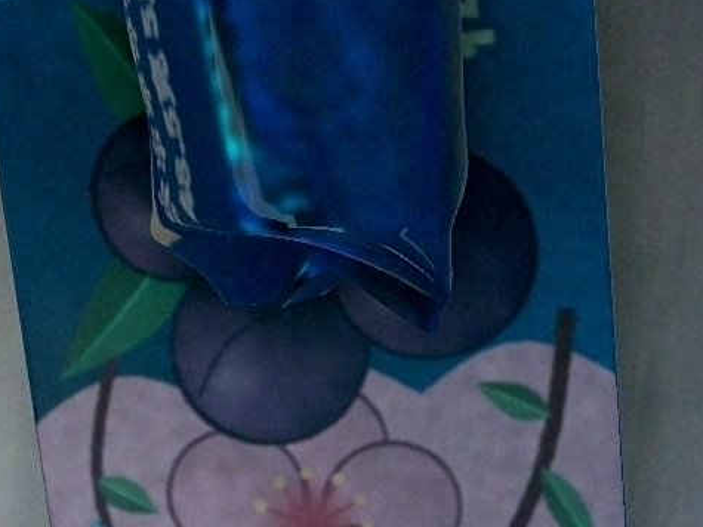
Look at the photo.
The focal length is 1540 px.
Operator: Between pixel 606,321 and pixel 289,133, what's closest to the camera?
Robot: Pixel 289,133
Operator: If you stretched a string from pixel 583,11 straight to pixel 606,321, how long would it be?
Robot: 4.7 cm
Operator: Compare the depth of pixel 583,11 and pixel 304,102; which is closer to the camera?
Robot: Pixel 304,102
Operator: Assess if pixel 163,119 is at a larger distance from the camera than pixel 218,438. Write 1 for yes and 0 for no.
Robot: 0
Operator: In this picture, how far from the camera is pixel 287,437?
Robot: 24.1 cm
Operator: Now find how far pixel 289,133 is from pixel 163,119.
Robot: 1.9 cm
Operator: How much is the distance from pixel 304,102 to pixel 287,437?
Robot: 7.0 cm
